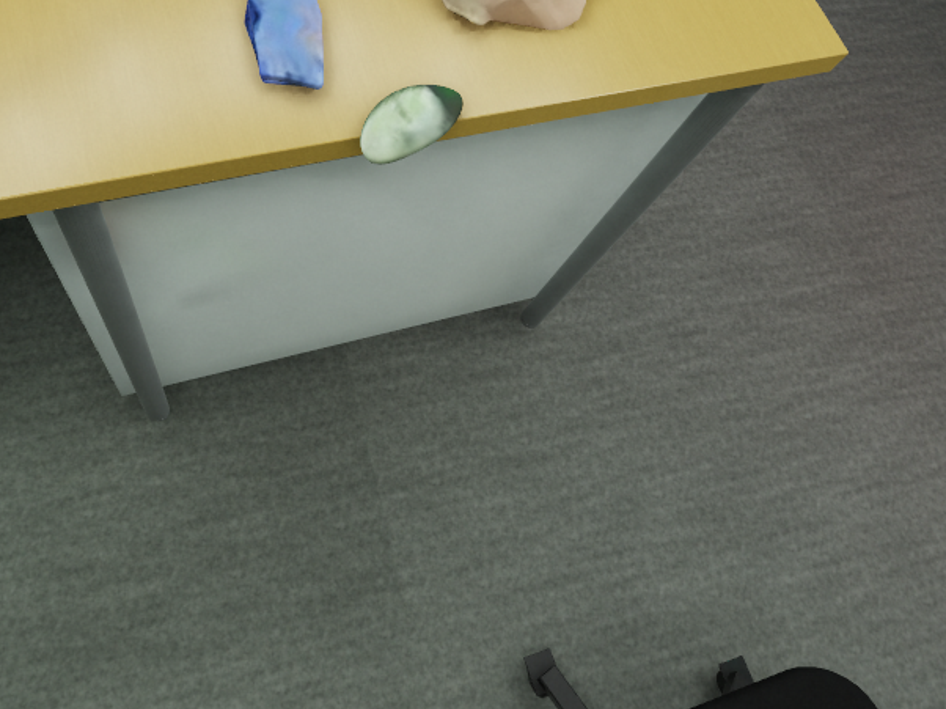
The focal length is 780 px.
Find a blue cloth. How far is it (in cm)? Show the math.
Position in the image: (288, 0)
Opposite edges: (243, 22), (322, 22)
Apparent span = 322 - 243 = 79 px
Physical span ~ 7.6 cm
Depth = focal length * physical span / apparent span = 780 * 7.6 / 79 = 75.0 cm
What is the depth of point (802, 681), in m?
0.932
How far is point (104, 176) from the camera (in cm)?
68.3
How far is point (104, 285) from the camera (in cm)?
88.9
